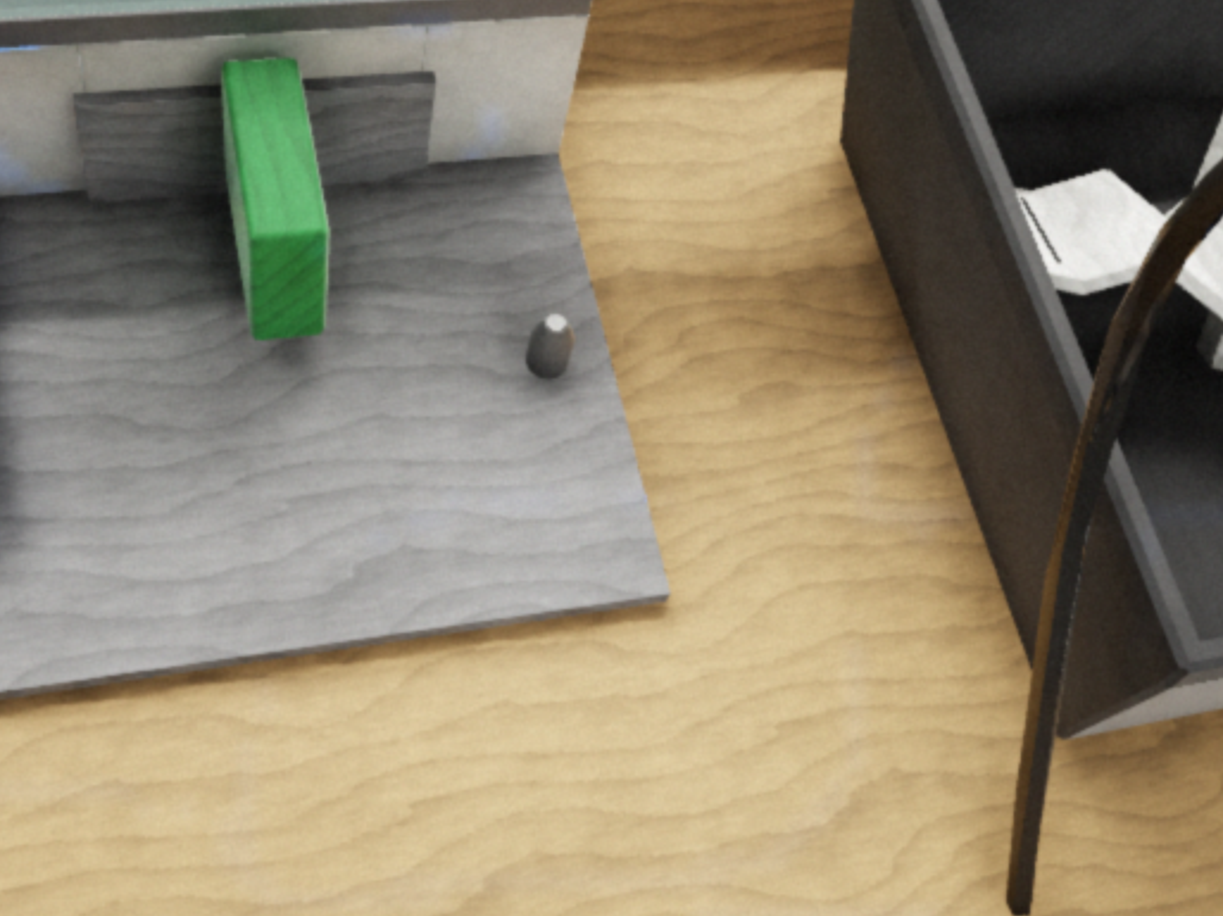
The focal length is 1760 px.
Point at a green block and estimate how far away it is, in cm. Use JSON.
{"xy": [336, 124], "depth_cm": 31.8}
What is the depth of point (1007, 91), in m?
0.360
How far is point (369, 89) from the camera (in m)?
0.311
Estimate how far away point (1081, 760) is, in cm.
30.9
